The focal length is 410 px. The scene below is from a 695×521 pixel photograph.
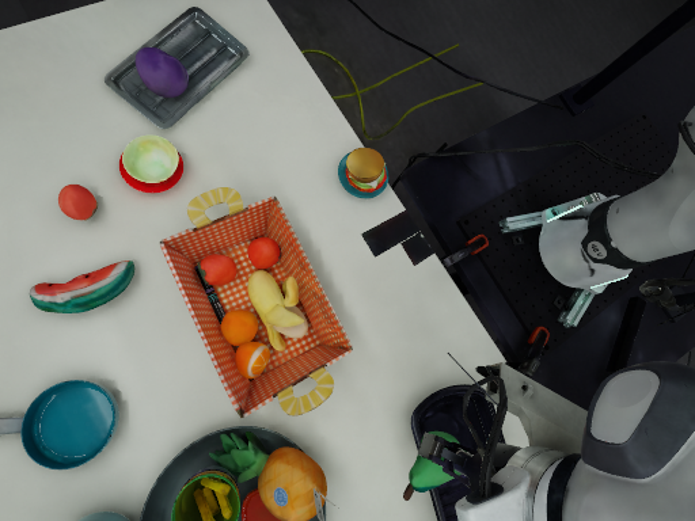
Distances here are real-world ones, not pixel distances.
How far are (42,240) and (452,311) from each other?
0.68m

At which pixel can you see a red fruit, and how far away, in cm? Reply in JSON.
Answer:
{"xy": [226, 269], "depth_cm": 61.9}

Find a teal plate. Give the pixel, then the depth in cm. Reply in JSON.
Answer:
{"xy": [345, 181], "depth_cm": 75.7}

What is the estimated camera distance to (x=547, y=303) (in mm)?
793

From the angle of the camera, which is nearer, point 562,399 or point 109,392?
point 562,399

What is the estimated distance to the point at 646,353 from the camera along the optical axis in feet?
2.73

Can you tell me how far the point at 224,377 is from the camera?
0.54 meters

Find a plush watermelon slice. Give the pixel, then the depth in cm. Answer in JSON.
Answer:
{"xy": [71, 301], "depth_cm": 57.4}

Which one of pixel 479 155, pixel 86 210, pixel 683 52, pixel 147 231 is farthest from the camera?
pixel 683 52

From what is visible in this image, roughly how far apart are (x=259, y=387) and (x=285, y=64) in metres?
0.60

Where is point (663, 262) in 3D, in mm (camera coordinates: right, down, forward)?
(698, 4, 901)

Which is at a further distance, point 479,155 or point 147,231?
point 479,155

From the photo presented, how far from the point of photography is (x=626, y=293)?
0.86 m

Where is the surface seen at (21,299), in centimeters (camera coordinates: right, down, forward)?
(-47.8, 5.7, 59.8)

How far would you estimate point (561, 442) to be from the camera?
1.309 ft

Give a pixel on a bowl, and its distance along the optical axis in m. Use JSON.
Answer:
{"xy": [149, 158], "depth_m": 0.683}

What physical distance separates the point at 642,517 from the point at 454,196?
2.071ft

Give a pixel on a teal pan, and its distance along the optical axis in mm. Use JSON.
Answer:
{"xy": [75, 437], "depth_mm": 570}

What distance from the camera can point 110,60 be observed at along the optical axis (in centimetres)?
71.7

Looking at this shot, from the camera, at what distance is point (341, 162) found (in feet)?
2.50

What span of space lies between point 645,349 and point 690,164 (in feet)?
1.60

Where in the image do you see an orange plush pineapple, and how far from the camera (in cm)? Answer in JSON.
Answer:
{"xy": [300, 495], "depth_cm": 52.5}

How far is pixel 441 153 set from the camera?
809 millimetres
